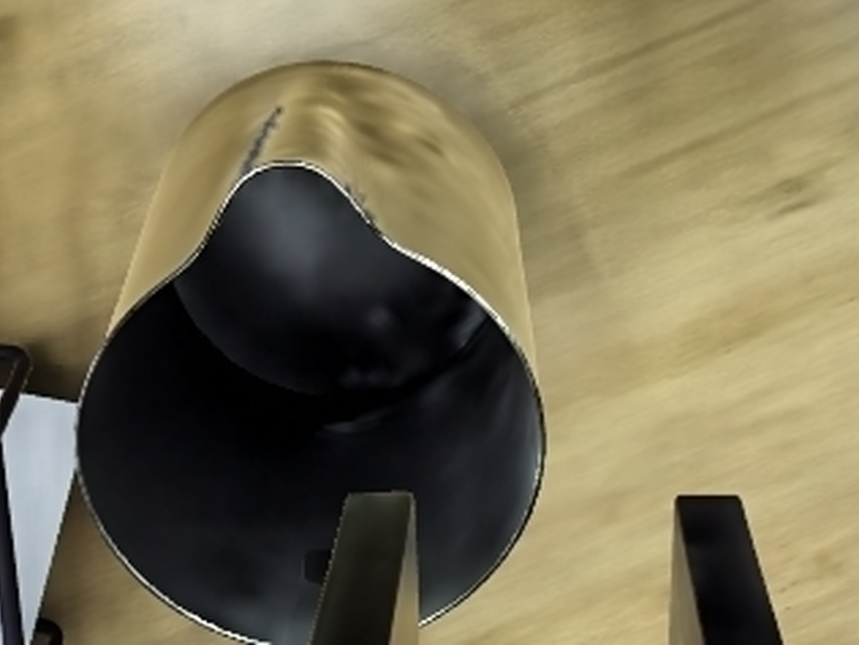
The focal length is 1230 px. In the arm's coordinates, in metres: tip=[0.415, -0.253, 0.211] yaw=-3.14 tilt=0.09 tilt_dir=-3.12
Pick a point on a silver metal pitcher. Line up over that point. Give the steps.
Silver metal pitcher: pixel (224, 357)
Spot straight below the gripper: (486, 205)
Gap right in the image: about -0.056 m
Gap up in the image: about -0.032 m
Image right, in the arm's axes = (cos(yaw), sin(yaw)) = (cos(-3.14), sin(-3.14)) = (-1.000, -0.002)
Image up, in the arm's axes = (-sin(yaw), cos(yaw)) = (0.002, -1.000)
Move = gap right * image right + gap up * image up = -0.056 * (-1.000, -0.002) + (-0.032) * (0.002, -1.000) = (0.056, 0.032) m
Goal = tip + move = (0.415, -0.253) + (0.056, 0.032) = (0.471, -0.221) m
Distance to move = sqrt(0.056^2 + 0.032^2) = 0.064 m
Lined up already (within 0.02 m)? 0.064 >= 0.02, so no
